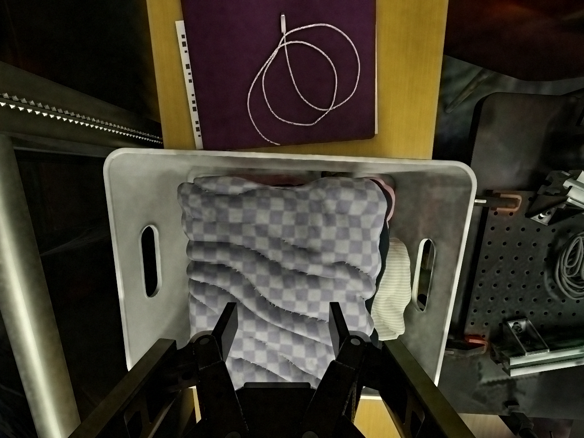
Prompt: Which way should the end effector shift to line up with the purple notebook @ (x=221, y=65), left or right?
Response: Left, that's it.

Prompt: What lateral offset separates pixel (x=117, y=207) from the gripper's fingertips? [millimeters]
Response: Roughly 186 millimeters to the left.

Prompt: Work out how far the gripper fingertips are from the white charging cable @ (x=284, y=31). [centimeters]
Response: Roughly 38.7 centimeters.

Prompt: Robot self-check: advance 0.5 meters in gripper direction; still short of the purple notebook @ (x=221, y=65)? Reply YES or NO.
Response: NO

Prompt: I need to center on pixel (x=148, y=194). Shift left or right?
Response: Going by the photo, left.

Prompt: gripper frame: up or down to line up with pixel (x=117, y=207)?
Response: Shift up.

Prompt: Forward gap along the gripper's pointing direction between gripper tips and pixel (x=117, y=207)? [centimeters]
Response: Pixel (x=117, y=207): 8.2 centimeters.

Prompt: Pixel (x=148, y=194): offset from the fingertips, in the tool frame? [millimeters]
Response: It's 183 millimeters to the left, 81 millimeters up and 133 millimeters forward in the gripper's frame.

